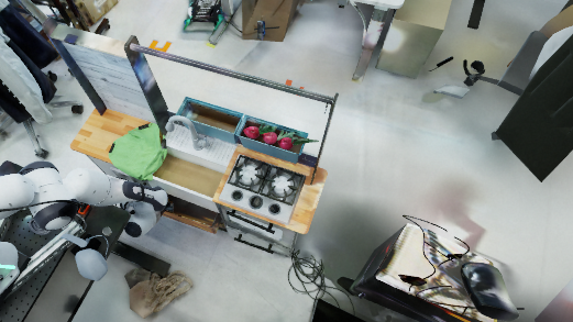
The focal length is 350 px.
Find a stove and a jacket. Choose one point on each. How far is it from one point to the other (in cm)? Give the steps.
Stove: at (287, 192), depth ~ 139.0 cm
Jacket: at (2, 77), depth ~ 164.8 cm
Difference in the image plane ~ 141.2 cm
Depth difference = 164.8 - 139.0 = 25.8 cm
Straight-line distance = sqrt(difference in the image plane**2 + depth difference**2) = sqrt(141.2**2 + 25.8**2) = 143.5 cm
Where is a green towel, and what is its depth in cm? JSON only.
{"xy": [142, 142], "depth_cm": 154.4}
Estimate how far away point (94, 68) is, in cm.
137.9
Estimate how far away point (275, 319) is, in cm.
172.7
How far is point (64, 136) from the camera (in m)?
2.30
